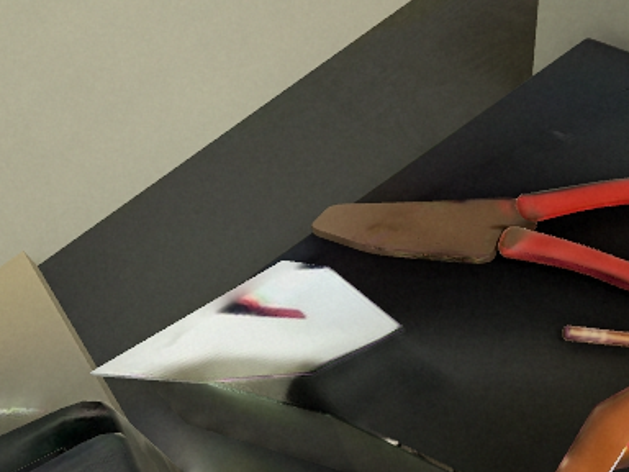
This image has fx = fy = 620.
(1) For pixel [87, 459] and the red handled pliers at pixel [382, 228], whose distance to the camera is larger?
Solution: The red handled pliers at pixel [382, 228].
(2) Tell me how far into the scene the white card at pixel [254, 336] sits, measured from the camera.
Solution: About 25.9 cm.
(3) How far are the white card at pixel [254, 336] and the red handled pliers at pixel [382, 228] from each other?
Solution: About 7.3 cm.
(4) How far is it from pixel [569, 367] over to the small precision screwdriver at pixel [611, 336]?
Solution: About 1.8 cm.
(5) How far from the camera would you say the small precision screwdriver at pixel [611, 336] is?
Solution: About 22.9 cm.
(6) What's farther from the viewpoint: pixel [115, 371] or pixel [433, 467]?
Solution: Pixel [115, 371].
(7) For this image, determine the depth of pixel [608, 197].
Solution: About 26.2 cm.
